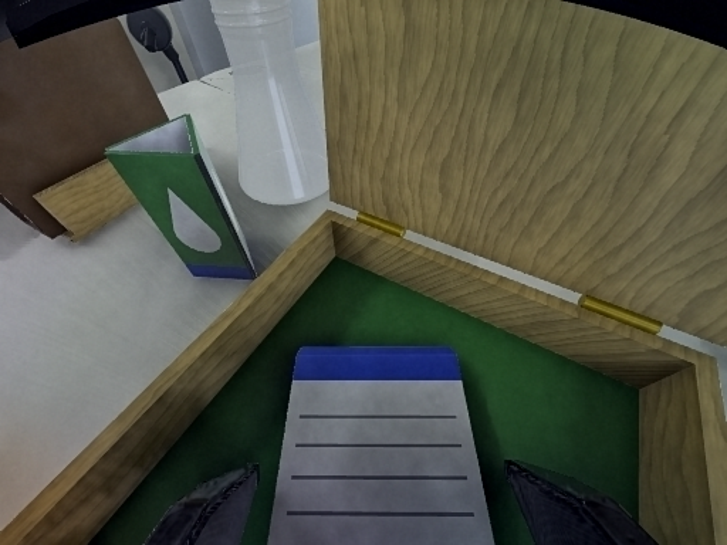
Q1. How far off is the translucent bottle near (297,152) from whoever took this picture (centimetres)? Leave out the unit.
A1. 23

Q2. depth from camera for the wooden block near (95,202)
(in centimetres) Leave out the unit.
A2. 23

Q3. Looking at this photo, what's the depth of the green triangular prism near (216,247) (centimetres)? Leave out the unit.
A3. 18

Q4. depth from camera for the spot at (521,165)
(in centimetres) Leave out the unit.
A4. 9

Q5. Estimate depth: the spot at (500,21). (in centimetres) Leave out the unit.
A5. 7

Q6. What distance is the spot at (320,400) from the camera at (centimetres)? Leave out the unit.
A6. 10

